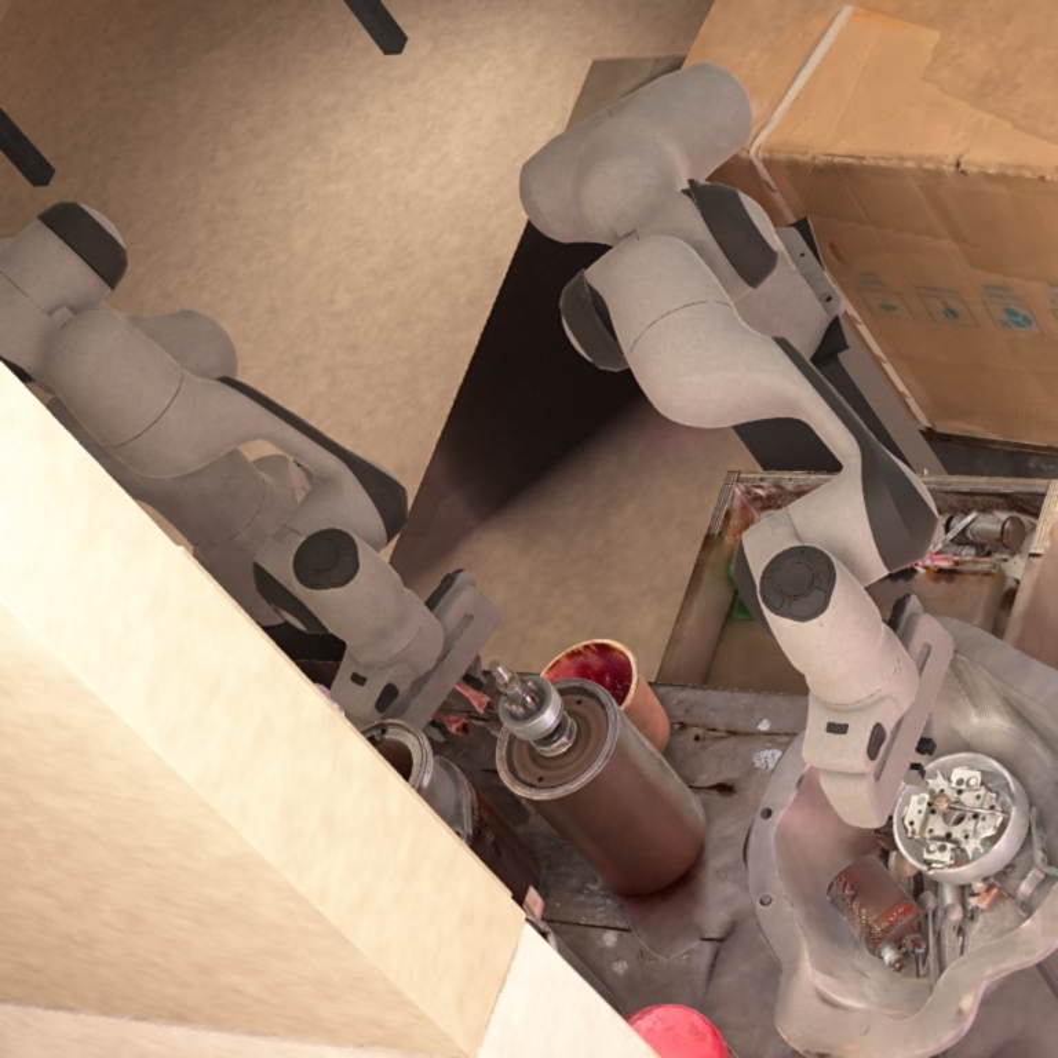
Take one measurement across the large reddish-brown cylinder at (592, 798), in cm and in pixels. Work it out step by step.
Physical size ≈ 12.7 cm
Endpoints: (556, 832), (652, 745)
Apparent size = √((652 − 556)² + (832 − 745)²) = 130 px
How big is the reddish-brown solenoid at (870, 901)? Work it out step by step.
Physical size ≈ 10.4 cm
Endpoints: (842, 869), (916, 955)
Apparent size = √((916 − 842)² + (955 − 869)²) = 113 px
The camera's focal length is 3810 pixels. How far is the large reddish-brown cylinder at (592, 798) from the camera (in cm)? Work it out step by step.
Distance = focal length × physical size ÷ apparent size = 3810 × 12.7 ÷ 130 = 372.2 cm
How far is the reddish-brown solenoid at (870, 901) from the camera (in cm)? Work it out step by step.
Distance = focal length × physical size ÷ apparent size = 3810 × 10.4 ÷ 113 = 350.7 cm
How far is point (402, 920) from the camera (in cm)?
286.9
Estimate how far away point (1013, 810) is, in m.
3.48
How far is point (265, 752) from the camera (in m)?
2.72
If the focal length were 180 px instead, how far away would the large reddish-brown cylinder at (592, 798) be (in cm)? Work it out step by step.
Distance = focal length × physical size ÷ apparent size = 180 × 12.7 ÷ 130 = 17.6 cm
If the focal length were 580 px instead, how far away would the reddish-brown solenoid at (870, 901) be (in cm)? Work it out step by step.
Distance = focal length × physical size ÷ apparent size = 580 × 10.4 ÷ 113 = 53.4 cm
